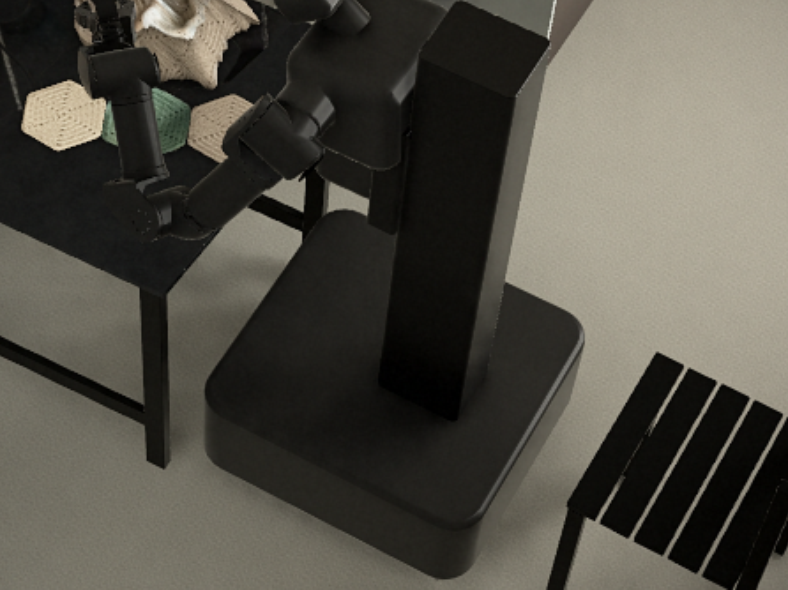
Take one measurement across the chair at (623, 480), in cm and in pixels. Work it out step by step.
Physical size ≈ 13.2 cm
Endpoints: (590, 461), (651, 496)
Apparent size = √((651 - 590)² + (496 - 461)²) = 70 px
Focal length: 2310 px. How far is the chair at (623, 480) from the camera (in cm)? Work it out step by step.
Depth = focal length × physical size / apparent size = 2310 × 13.2 / 70 = 435.6 cm
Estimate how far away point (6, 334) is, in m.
5.01
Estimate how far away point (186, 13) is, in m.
4.51
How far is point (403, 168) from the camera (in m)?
4.00
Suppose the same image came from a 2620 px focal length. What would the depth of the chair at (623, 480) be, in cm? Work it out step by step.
Depth = focal length × physical size / apparent size = 2620 × 13.2 / 70 = 494.1 cm
